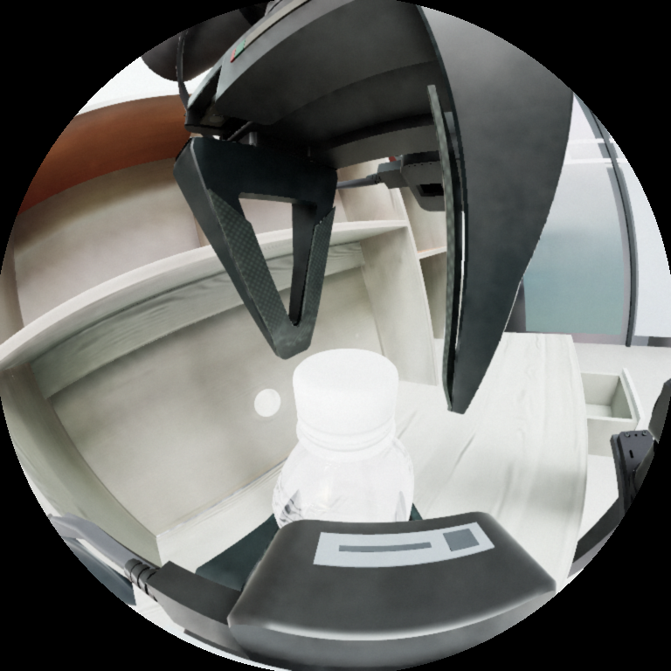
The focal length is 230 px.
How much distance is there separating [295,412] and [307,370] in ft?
1.17

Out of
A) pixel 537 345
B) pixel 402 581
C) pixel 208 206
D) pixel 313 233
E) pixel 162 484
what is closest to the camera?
pixel 402 581

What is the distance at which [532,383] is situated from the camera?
34.7 cm

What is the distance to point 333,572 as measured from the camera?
1.8 centimetres

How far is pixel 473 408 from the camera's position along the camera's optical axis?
36.0 cm

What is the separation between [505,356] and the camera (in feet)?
1.55

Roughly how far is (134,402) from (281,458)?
0.872 feet

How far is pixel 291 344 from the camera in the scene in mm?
82

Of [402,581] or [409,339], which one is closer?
[402,581]

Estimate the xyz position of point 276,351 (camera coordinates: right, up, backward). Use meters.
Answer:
(-0.020, -0.006, -0.080)

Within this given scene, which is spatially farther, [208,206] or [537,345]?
[537,345]

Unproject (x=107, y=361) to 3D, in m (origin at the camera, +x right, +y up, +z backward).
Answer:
(-0.279, -0.031, -0.189)

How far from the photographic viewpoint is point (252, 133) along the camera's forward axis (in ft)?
0.18

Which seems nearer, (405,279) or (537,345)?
(405,279)

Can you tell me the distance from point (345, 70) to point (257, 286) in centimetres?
6.1

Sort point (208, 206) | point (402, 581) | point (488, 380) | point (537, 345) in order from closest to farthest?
1. point (402, 581)
2. point (208, 206)
3. point (488, 380)
4. point (537, 345)

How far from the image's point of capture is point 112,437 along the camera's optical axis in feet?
0.64

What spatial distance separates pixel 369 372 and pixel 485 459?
12.62 inches

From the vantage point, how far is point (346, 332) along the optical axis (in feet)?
1.54

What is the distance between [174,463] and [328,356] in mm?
345

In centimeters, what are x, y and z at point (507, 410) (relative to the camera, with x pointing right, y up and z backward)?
(30.0, -13.0, -31.9)

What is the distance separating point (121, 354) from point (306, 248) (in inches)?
11.14

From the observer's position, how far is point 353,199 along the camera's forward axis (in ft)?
1.40
